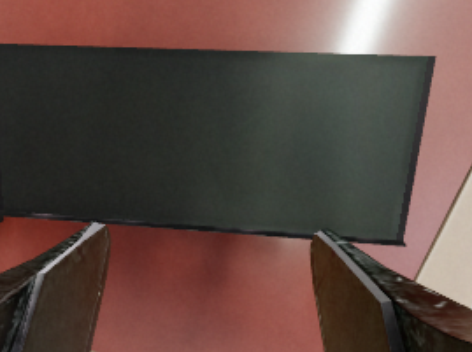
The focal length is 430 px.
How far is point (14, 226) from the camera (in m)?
0.296
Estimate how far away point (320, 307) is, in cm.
13.5
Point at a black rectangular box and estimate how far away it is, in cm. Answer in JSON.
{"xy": [330, 135], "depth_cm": 16.9}
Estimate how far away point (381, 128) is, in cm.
16.6
